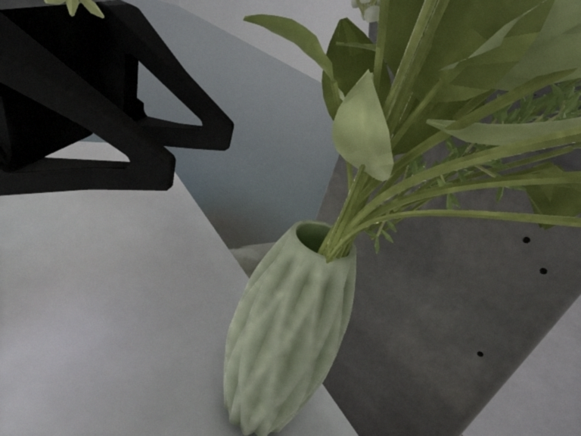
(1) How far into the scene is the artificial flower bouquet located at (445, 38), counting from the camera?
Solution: About 8.5 centimetres
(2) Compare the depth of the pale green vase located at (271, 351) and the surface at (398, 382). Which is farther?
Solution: The surface at (398, 382)
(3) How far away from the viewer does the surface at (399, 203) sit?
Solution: About 13.2 centimetres
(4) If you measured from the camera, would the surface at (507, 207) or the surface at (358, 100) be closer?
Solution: The surface at (358, 100)
